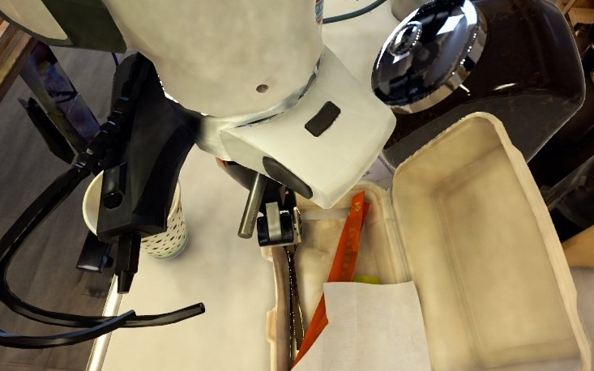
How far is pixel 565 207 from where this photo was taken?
45.6cm

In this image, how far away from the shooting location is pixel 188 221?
48.7cm

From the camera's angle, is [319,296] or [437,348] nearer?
[437,348]

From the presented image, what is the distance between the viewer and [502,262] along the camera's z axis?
376mm

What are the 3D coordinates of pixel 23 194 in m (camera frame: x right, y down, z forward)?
(-1.004, 0.031, 1.465)

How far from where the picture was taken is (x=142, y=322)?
21.1 centimetres

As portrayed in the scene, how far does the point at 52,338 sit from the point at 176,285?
260 millimetres

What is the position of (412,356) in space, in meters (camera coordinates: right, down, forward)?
(0.113, 0.167, 0.390)

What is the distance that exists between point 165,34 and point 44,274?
1462mm

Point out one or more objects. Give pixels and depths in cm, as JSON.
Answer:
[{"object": "blue cable", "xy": [356, 14], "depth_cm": 59.7}, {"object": "metallic utensil", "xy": [293, 349], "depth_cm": 41.6}]

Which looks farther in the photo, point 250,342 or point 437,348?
point 250,342

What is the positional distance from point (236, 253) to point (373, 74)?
0.854 feet

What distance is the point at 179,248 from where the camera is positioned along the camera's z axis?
454 millimetres

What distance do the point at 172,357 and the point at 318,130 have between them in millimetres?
327

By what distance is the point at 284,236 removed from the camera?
0.299 meters

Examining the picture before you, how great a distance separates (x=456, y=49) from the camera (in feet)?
1.203

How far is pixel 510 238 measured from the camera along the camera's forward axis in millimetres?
372

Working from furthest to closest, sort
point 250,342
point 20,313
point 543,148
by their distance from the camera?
1. point 543,148
2. point 250,342
3. point 20,313
